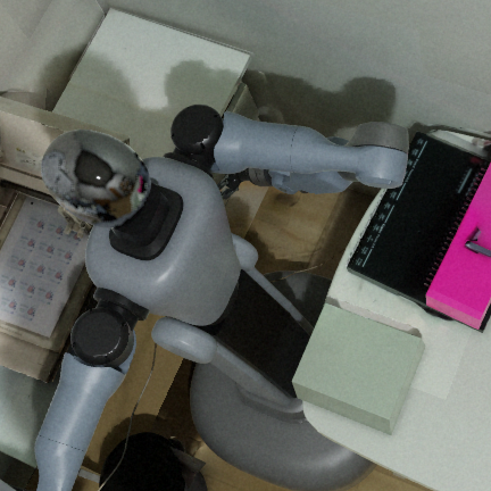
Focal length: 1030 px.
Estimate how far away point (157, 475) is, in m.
2.61
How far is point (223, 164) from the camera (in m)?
1.92
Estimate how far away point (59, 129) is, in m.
2.22
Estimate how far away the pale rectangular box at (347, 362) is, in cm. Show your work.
Physical size ≈ 23.7 cm
Opposite edges: (305, 346), (410, 388)
Apparent size = √((410 − 305)² + (388 − 346)²) = 113 px
Distance = focal length × physical size / apparent size = 1030 × 23.7 / 113 = 216.0 cm
